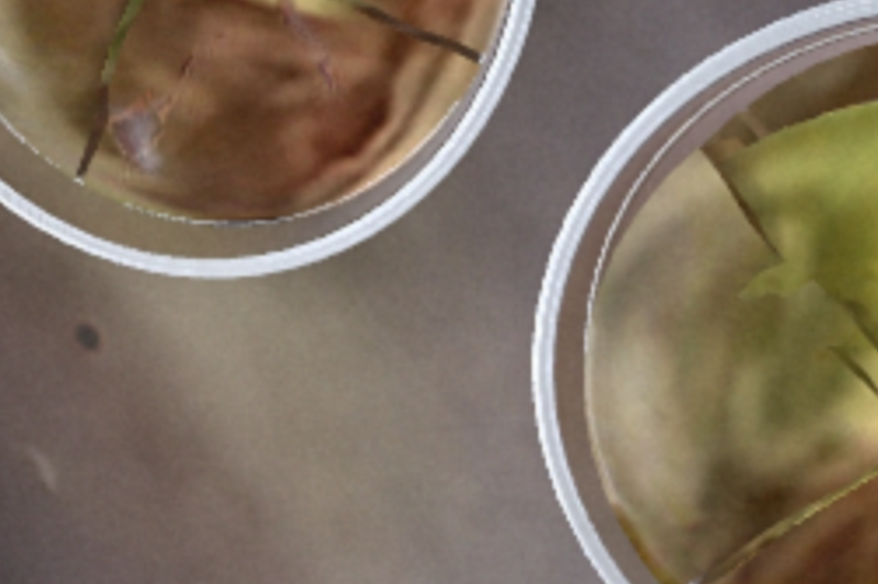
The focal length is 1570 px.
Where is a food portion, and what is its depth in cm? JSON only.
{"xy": [225, 12], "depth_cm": 30.2}
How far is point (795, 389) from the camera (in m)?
0.291
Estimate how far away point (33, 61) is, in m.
0.313
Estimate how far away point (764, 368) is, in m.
0.285
